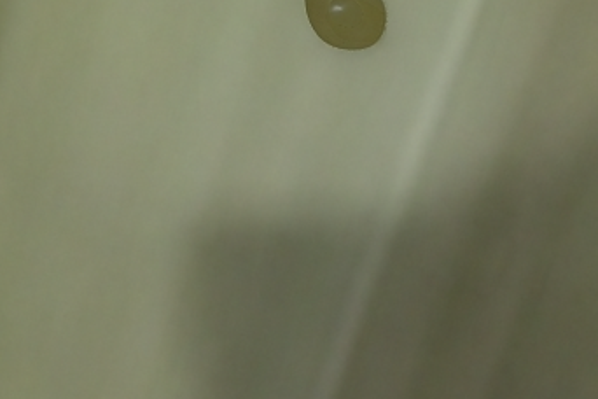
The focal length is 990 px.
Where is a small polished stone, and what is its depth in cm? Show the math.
Position in the image: (329, 6)
Opposite edges: (306, 10), (384, 10)
Span in pixels = 384 - 306 = 78 px
True span: about 1.5 cm
Depth = focal length * true span / span in pixels = 990 * 1.5 / 78 = 19.0 cm
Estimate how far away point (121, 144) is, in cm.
19.8
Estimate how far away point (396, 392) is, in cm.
21.0
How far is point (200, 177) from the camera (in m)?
0.199
